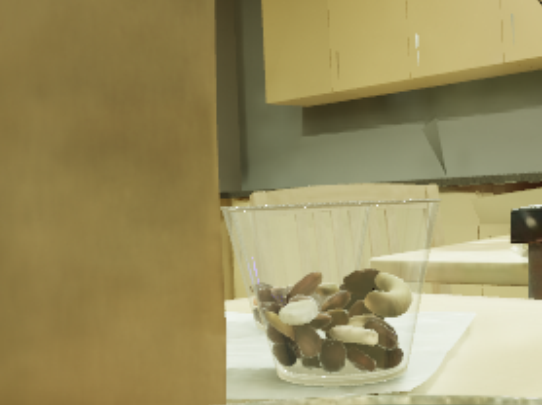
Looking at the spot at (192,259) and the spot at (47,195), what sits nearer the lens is the spot at (47,195).
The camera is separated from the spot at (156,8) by 0.209 m.
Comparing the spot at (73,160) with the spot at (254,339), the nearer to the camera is the spot at (73,160).
